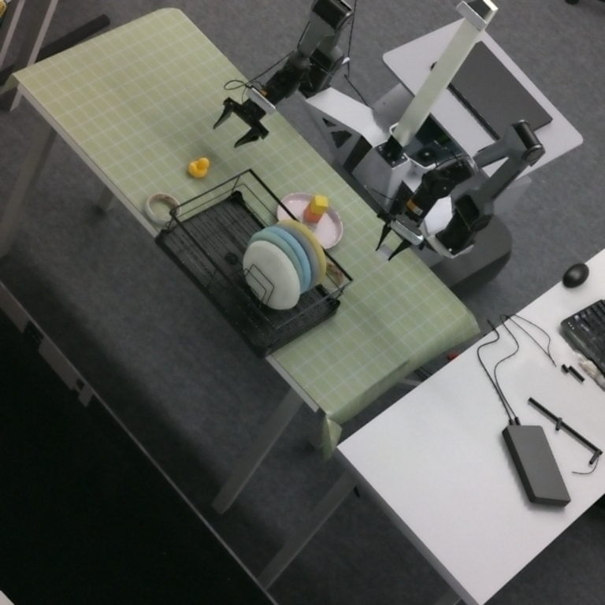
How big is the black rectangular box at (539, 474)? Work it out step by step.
True size ≈ 21.9 cm
Opposite edges: (520, 425), (552, 505)
Apparent size = √((552 - 520)² + (505 - 425)²) = 86 px
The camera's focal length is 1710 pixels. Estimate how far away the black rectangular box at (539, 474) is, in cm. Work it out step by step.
Distance from the camera = focal length · true size / apparent size = 1710 · 21.9 / 86 = 435.5 cm
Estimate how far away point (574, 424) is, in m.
4.408
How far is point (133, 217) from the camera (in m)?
5.220
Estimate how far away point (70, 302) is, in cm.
494.1
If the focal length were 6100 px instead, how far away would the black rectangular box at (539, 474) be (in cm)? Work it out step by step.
Distance from the camera = focal length · true size / apparent size = 6100 · 21.9 / 86 = 1553.4 cm
